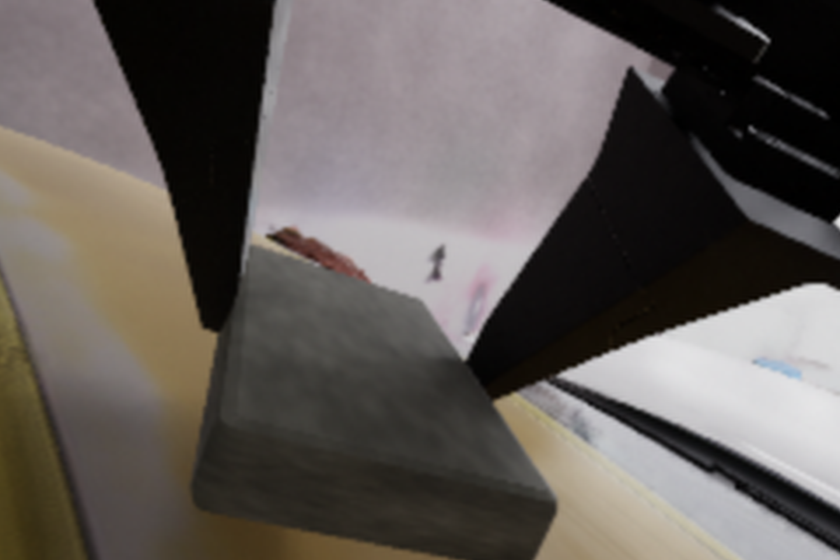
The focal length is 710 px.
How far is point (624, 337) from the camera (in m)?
0.125
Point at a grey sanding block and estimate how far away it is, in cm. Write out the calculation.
Position in the image: (376, 414)
Opposite edges: (210, 374), (513, 433)
Size in pixels = √((513 - 210)² + (433 - 374)²) = 309 px
Real size ≈ 5.1 cm
Distance from the camera = focal length · real size / size in pixels = 710 · 5.1 / 309 = 11.7 cm
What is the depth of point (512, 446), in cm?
11.7
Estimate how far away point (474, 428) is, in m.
0.118
